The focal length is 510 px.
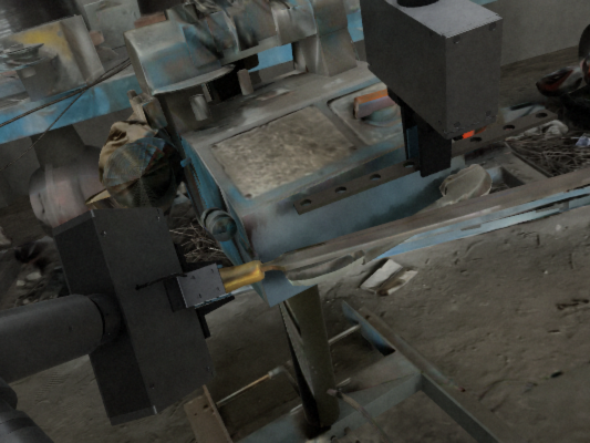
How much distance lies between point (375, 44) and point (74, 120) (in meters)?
1.237

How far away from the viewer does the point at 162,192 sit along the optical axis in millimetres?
622

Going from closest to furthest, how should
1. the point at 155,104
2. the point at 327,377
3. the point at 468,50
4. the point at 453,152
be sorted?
the point at 468,50
the point at 453,152
the point at 155,104
the point at 327,377

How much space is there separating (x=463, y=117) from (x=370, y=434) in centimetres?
101.9

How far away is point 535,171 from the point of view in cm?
189.3

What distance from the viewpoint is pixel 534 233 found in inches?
67.77

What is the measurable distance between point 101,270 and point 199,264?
0.122m

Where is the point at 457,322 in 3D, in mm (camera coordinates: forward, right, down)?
(1479, 465, 290)

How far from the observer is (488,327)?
1436mm

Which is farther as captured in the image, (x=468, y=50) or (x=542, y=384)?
(x=542, y=384)

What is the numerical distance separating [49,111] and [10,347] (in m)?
1.355

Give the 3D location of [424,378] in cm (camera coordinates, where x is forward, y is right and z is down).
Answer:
(112.7, 28.2, 34.2)

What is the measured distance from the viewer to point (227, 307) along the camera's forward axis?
1.749 metres

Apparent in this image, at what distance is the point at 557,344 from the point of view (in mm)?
1323

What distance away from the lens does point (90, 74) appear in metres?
1.437

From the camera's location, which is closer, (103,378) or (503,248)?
(103,378)

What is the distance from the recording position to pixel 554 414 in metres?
1.155
